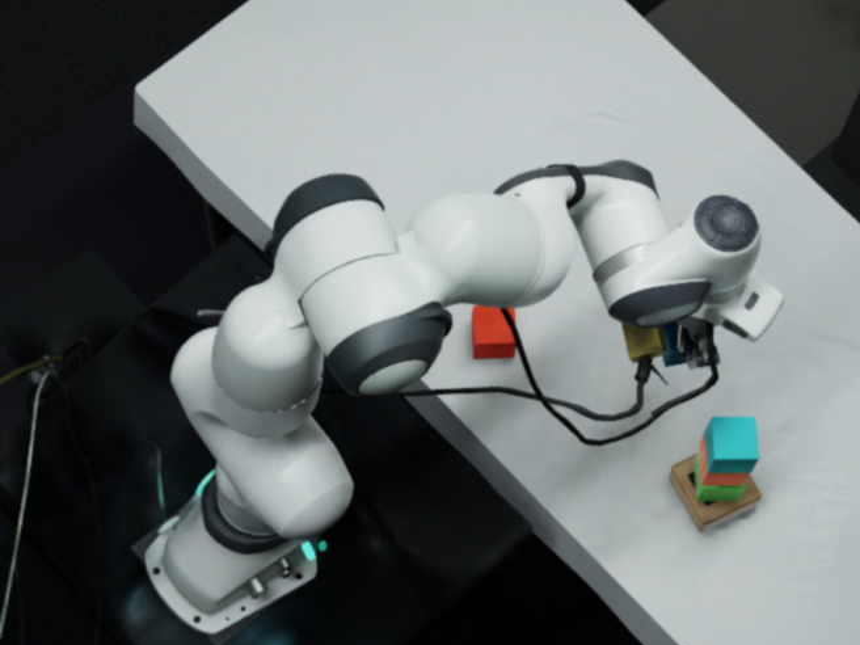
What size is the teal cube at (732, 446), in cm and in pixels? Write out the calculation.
Actual size ≈ 7.2 cm
Edges: (732, 416), (732, 473)
Apparent size = 473 - 416 = 57 px
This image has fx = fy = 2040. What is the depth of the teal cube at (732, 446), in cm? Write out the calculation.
Distance from the camera = focal length × actual size / apparent size = 2040 × 7.2 / 57 = 257.7 cm
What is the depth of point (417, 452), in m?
2.543
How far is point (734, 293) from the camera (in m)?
2.240
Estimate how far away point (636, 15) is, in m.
2.877
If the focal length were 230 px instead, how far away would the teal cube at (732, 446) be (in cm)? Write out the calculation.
Distance from the camera = focal length × actual size / apparent size = 230 × 7.2 / 57 = 29.1 cm
